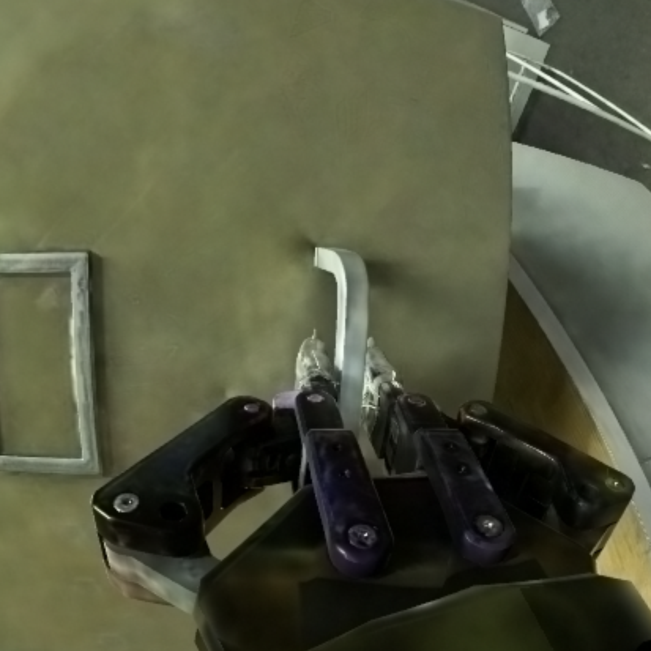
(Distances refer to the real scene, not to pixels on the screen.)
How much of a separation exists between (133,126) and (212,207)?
1.68 inches

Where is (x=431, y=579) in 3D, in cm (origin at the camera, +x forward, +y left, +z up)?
(7.4, -2.1, -4.6)

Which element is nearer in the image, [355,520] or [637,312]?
[355,520]

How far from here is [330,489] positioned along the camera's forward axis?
3.42 inches

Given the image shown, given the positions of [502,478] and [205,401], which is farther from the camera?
[205,401]

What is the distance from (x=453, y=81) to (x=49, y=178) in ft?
0.573

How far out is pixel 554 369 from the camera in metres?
0.331

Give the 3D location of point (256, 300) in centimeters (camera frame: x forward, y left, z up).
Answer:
(17.1, 2.6, 1.0)

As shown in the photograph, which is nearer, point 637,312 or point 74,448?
point 74,448

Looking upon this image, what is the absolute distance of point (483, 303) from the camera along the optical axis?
207mm

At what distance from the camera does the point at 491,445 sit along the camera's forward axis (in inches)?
5.36

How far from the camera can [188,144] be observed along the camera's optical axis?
15.3 centimetres

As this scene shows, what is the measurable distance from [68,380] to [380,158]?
0.152 metres

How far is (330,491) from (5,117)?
0.545ft

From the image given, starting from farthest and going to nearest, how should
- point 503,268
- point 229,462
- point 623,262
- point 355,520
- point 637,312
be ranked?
point 623,262 → point 637,312 → point 503,268 → point 229,462 → point 355,520

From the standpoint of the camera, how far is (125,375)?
0.160 metres

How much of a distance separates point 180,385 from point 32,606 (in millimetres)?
143

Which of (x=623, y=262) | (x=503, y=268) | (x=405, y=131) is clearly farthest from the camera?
(x=623, y=262)

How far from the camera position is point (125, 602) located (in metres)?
0.176

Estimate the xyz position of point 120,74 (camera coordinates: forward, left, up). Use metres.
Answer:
(0.139, 0.073, 0.094)

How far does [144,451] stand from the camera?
16.7cm

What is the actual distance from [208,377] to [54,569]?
120 mm

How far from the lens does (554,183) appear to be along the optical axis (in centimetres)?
67.1
